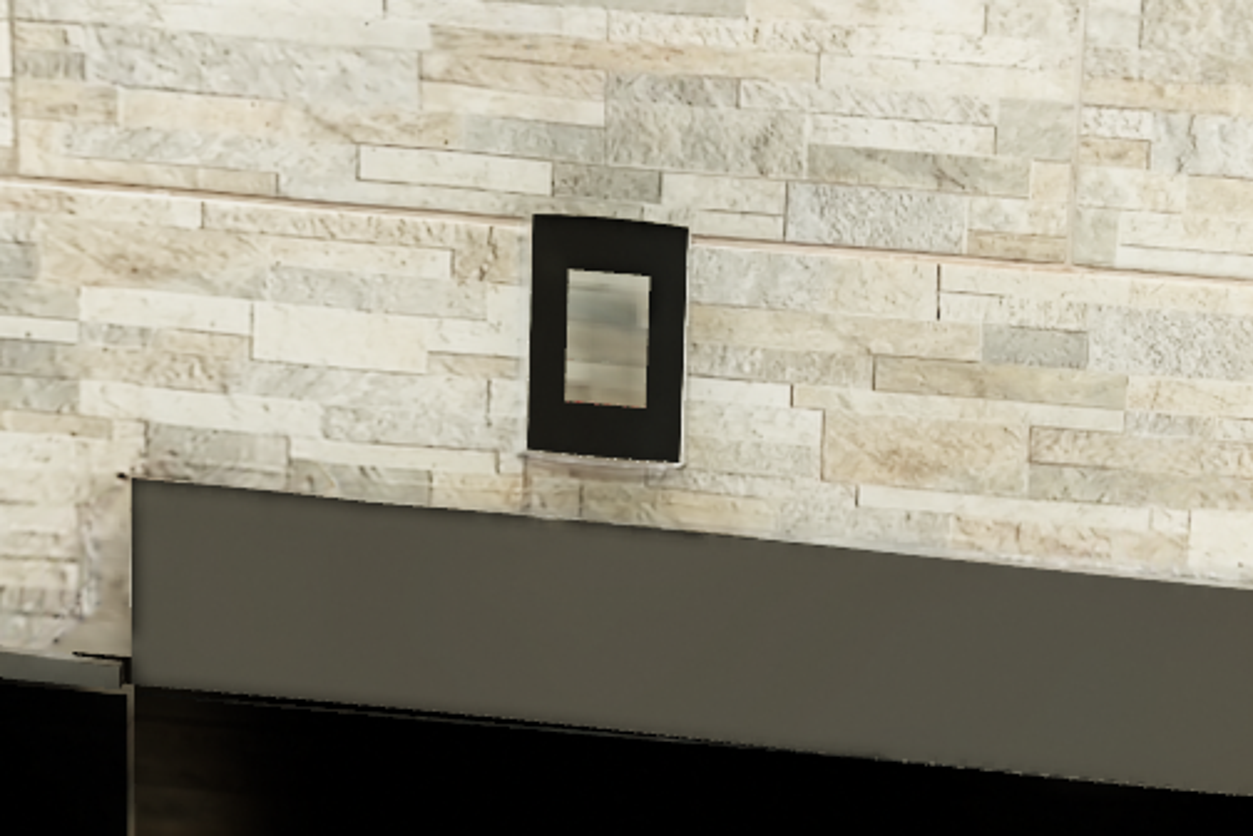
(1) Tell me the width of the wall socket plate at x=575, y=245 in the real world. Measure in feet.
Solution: 0.3
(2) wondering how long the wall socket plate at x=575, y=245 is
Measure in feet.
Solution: 0.4
